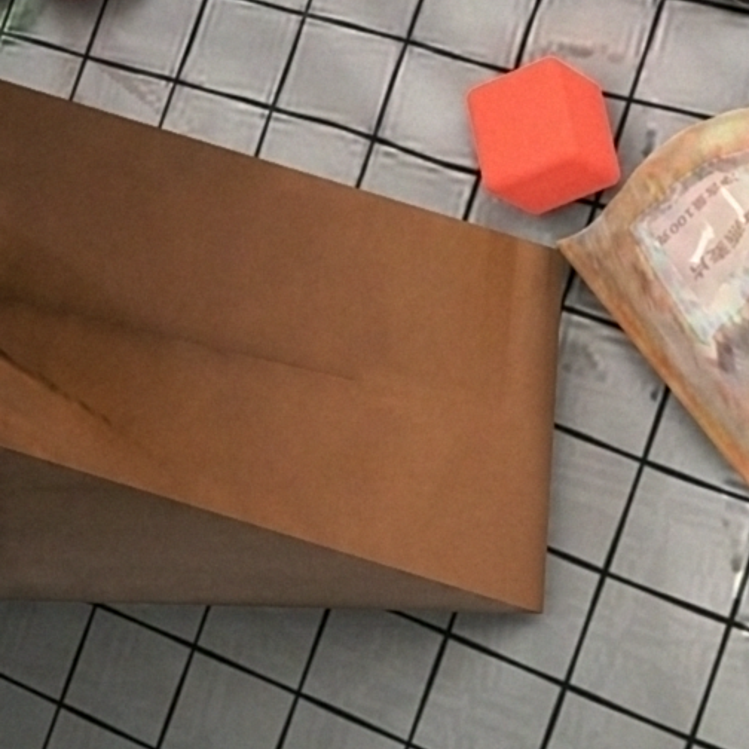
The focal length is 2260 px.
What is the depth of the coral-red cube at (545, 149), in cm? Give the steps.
True size: about 5.1 cm
Opposite edges: (526, 65), (558, 206)
Apparent size = sqrt((558 - 526)^2 + (206 - 65)^2) = 145 px
Depth = focal length * true size / apparent size = 2260 * 5.1 / 145 = 79.5 cm
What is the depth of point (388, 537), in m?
0.66
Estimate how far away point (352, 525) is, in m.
0.65
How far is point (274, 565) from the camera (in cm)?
67.5
